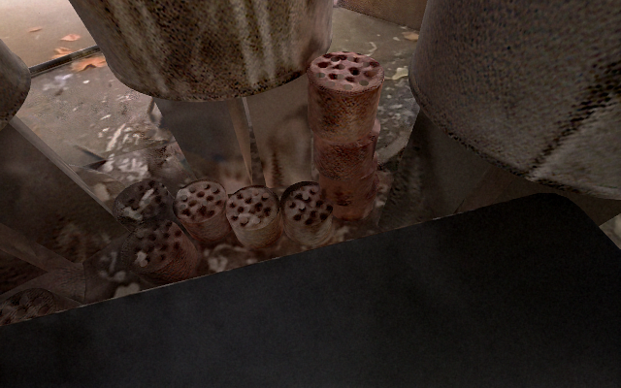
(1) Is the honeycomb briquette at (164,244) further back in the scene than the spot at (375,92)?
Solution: Yes
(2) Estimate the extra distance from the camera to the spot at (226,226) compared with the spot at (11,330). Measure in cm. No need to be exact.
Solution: 36 centimeters
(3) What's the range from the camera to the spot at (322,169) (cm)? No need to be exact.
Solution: 46 centimeters
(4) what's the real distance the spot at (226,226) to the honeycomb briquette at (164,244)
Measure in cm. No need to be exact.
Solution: 12 centimeters
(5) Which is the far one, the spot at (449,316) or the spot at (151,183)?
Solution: The spot at (151,183)
